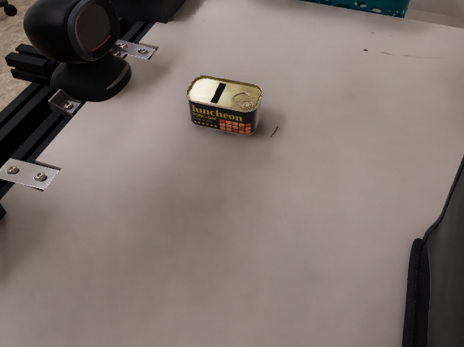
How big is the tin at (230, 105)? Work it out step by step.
True size ≈ 10.1 cm
Edges: (187, 97), (260, 111)
Apparent size = √((260 − 187)² + (111 − 97)²) = 74 px
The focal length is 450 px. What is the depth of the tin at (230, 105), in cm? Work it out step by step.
Distance = focal length × true size / apparent size = 450 × 10.1 / 74 = 61.4 cm
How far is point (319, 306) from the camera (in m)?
0.451
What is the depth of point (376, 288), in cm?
46.6
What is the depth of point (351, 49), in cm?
77.1
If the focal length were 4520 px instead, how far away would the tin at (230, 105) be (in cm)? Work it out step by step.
Distance = focal length × true size / apparent size = 4520 × 10.1 / 74 = 616.9 cm
